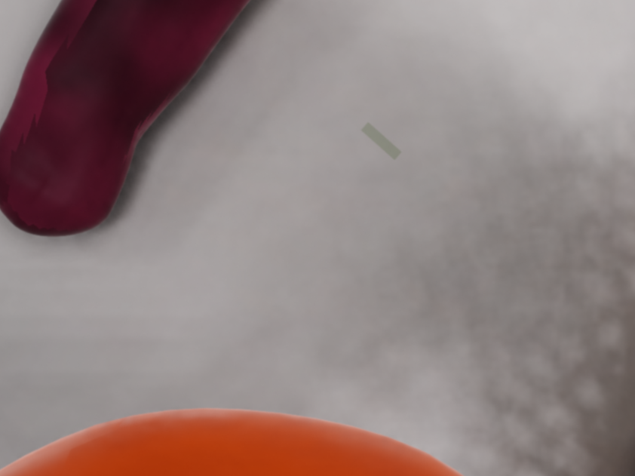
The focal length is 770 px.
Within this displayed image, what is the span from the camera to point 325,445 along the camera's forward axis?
67 millimetres

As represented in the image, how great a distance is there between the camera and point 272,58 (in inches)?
6.89

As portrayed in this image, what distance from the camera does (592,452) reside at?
0.575 ft

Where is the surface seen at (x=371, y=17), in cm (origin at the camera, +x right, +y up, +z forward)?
(1.2, 5.0, 17.7)

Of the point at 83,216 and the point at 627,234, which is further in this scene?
the point at 627,234

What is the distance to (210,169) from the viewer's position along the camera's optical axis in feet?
0.568

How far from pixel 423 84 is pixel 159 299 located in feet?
0.252

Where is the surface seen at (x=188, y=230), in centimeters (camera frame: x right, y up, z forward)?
(-2.9, 0.2, 17.2)

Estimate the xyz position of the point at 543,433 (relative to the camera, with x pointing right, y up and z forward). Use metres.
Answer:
(0.051, -0.044, 0.175)

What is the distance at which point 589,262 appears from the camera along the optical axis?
0.581 ft

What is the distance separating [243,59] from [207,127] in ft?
0.057

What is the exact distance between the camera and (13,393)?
16.9cm

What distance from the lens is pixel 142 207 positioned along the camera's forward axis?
17.2 cm

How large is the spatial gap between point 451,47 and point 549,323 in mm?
66

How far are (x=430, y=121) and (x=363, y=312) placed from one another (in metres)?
0.046

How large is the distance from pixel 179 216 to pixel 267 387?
43 mm

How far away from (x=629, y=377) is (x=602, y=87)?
0.218 feet

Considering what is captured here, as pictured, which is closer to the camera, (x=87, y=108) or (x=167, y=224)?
(x=87, y=108)

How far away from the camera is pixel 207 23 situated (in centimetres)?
15.4

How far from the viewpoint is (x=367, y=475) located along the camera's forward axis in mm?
64

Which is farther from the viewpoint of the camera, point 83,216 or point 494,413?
point 494,413
